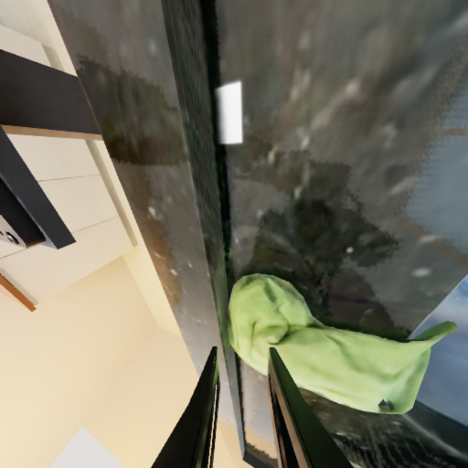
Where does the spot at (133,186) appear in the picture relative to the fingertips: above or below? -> In the picture, the spot at (133,186) is above the fingertips.
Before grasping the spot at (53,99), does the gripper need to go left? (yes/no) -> Yes
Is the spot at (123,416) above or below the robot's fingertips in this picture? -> The spot at (123,416) appears below the robot's fingertips in the picture.
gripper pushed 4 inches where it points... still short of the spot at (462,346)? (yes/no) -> No
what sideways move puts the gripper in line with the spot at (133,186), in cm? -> Maybe 5.4 centimetres to the left.
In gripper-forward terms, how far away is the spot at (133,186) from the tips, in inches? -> 0.4 inches along the approach axis.
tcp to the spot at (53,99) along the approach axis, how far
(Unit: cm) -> Estimated 8.0 centimetres.
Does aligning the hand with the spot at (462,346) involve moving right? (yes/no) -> Yes
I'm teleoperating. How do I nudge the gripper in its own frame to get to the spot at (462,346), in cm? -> Go 24.6 centimetres to the right, 6.2 centimetres down and 4.5 centimetres forward.
